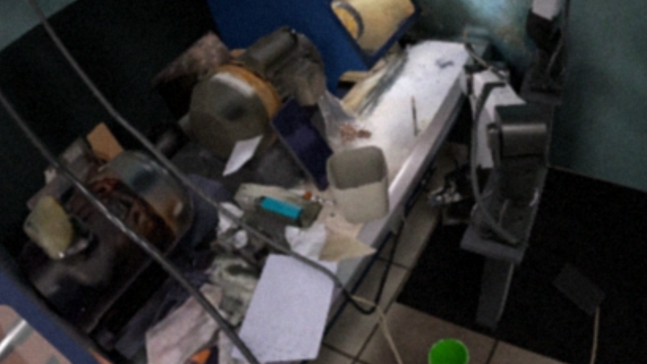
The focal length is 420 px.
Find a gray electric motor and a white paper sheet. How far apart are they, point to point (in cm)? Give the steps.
Gray electric motor: pixel (231, 119), depth ≈ 68.7 cm
White paper sheet: pixel (285, 334), depth ≈ 56.3 cm
Gap in the image plane ≈ 33.1 cm
Depth gap = 68.7 - 56.3 = 12.4 cm
Straight-line distance = √(gap in the image plane² + depth gap²) = √(33.1² + 12.4²) = 35.3 cm
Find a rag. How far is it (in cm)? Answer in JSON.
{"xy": [179, 331], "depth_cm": 58.5}
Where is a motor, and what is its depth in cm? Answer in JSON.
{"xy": [67, 246], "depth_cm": 48.7}
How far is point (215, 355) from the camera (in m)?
0.574
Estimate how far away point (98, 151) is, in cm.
72.6
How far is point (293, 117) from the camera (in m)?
0.731
